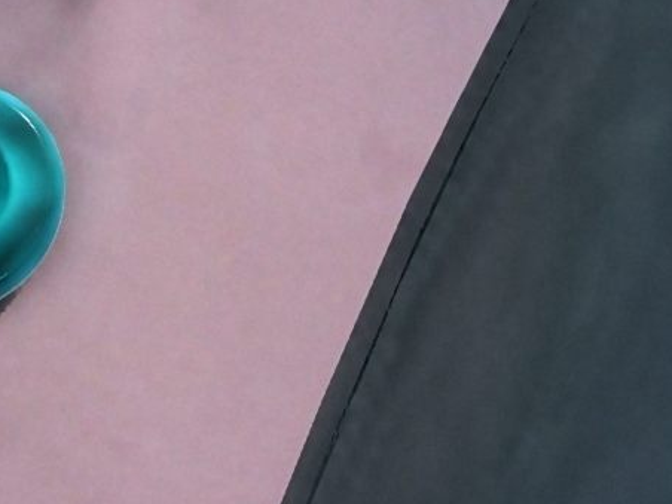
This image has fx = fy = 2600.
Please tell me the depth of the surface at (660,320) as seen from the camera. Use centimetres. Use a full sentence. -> The surface at (660,320) lies at roughly 14.4 cm from the camera.
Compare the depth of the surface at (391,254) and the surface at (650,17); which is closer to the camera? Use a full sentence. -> From the camera's viewpoint, the closer of the surface at (391,254) and the surface at (650,17) is the surface at (650,17).
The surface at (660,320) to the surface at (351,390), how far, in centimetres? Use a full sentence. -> The direct distance between the surface at (660,320) and the surface at (351,390) works out to 3.1 cm.
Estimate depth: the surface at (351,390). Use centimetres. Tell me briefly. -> The surface at (351,390) sits 16.9 cm from the camera.
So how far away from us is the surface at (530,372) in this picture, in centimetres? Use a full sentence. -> Measured from the camera, the surface at (530,372) is 15.0 cm away.
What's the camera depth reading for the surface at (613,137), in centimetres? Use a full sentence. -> The camera sees the surface at (613,137) at a depth of 14.9 cm.
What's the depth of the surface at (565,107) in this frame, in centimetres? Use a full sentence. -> The surface at (565,107) appears at a camera distance of 15.3 cm.
